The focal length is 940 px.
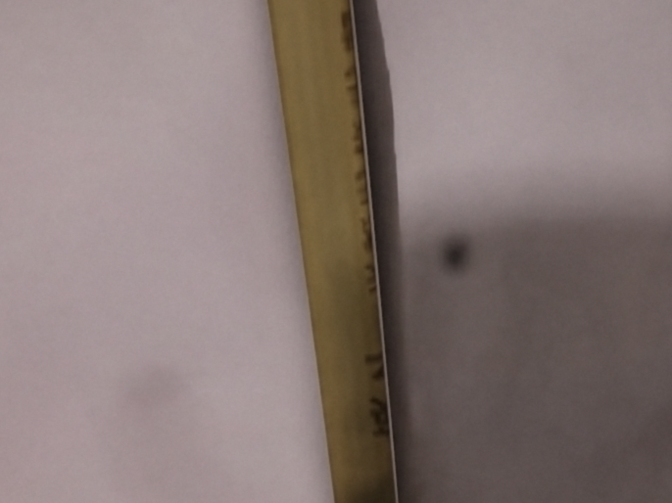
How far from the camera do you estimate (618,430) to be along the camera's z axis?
0.104 metres

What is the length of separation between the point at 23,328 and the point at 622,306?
64 millimetres

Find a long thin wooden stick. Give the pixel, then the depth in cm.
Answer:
[351,370], 9.6 cm

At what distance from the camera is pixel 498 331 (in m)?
0.098

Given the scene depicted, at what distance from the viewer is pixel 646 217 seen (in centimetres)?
9.3

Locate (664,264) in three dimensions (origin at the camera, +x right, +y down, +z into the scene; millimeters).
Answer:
(34, 1, 95)

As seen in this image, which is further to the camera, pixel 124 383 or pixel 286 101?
pixel 124 383

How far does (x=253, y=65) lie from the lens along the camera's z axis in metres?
0.087

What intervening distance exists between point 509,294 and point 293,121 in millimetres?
30

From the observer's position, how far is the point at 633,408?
0.102 metres

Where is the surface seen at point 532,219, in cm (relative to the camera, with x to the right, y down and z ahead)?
(2.0, -0.3, 9.4)

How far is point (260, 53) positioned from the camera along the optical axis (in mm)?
86

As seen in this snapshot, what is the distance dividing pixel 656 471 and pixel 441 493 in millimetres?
25

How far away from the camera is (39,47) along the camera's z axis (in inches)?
3.52

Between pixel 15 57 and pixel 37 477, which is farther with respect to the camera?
pixel 37 477

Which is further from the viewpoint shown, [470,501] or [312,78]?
[470,501]

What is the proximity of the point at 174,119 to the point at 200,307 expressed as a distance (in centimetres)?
2.2

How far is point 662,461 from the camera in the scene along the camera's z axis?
0.107 m
